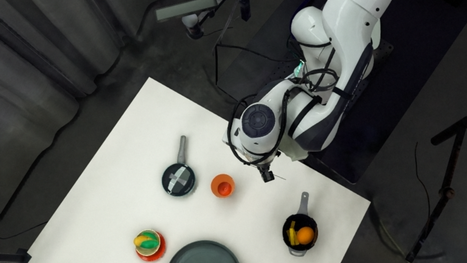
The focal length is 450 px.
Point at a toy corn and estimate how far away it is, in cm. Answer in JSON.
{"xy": [151, 238], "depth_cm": 147.1}
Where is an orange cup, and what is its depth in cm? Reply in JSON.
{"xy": [226, 184], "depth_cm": 155.9}
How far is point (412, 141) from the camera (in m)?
2.388
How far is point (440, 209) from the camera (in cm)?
128.4
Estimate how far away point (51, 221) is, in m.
1.527
